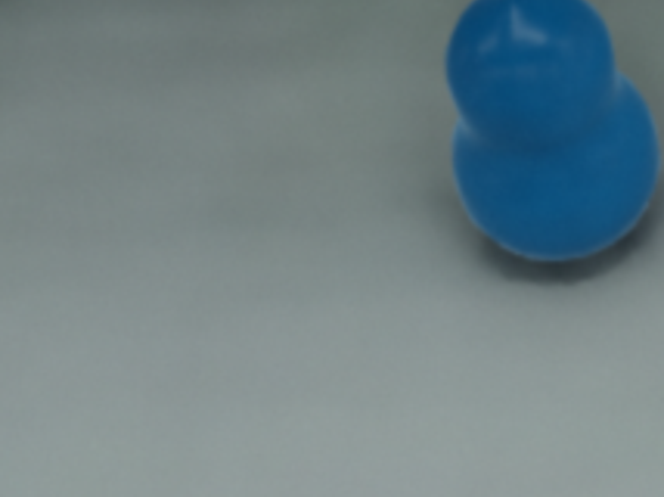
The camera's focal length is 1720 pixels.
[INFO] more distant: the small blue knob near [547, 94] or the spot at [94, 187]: spot at [94, 187]
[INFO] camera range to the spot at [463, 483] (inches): 7.5
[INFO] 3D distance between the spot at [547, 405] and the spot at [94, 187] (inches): 3.0
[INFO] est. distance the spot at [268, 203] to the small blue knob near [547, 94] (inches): 2.1
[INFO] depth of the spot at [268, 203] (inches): 8.9
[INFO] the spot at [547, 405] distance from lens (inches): 7.6
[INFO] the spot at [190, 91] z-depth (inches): 9.6
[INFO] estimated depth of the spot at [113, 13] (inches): 10.2
